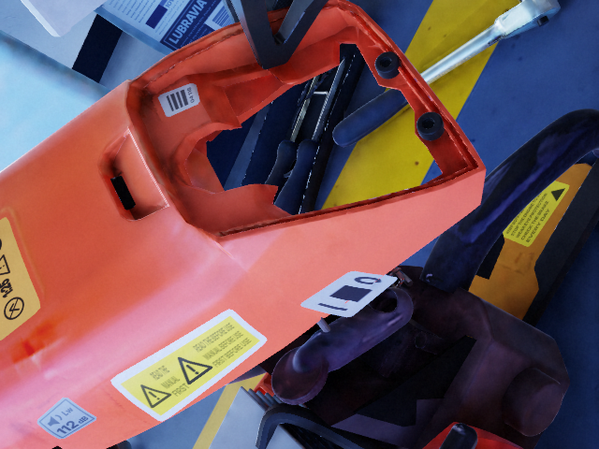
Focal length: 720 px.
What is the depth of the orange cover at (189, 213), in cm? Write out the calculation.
Physical size ≈ 12.7 cm
Edges: (118, 86), (270, 356)
Size in the image = sqrt((270 - 118)^2 + (356 - 86)^2) = 310 px
Distance = focal length * physical size / size in the image = 720 * 12.7 / 310 = 29.5 cm
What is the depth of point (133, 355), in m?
0.278
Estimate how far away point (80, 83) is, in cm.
66.0
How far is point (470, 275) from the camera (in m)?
0.442
